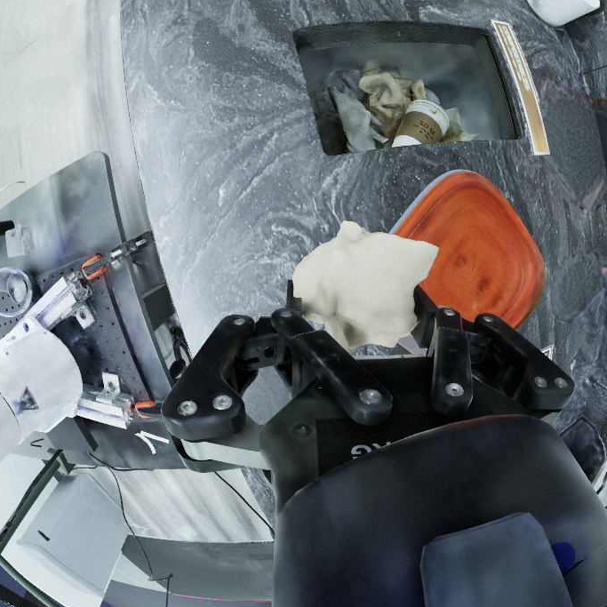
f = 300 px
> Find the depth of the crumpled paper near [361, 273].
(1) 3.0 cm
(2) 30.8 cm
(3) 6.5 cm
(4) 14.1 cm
(4) 14.1 cm
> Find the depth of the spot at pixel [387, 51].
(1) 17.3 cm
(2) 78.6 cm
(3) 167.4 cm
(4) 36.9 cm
(4) 36.9 cm
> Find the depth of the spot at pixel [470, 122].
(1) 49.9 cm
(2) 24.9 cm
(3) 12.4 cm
(1) 49.9 cm
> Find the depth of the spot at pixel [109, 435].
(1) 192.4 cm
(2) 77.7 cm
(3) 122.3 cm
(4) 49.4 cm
(4) 49.4 cm
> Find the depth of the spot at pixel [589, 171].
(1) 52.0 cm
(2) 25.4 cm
(2) 25.4 cm
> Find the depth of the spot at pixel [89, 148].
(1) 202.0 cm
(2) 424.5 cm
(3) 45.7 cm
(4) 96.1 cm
(4) 96.1 cm
